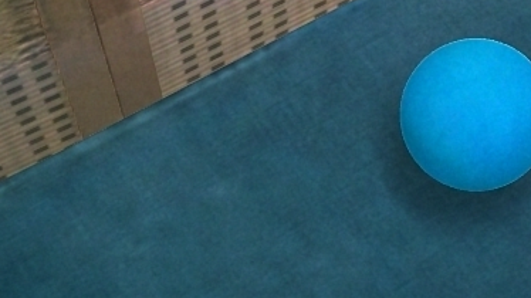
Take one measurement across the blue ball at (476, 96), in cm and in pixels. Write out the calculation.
True size ≈ 6.4 cm
Edge pixels: (476, 38), (476, 191)
Size in the image = 191 - 38 = 153 px
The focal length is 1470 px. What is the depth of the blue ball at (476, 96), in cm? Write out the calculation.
Depth = focal length * true size / size in the image = 1470 * 6.4 / 153 = 61.5 cm
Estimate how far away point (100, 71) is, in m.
1.104
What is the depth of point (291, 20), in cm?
122.1
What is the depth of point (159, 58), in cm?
115.0
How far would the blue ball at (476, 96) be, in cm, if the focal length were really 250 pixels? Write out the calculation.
Depth = focal length * true size / size in the image = 250 * 6.4 / 153 = 10.5 cm
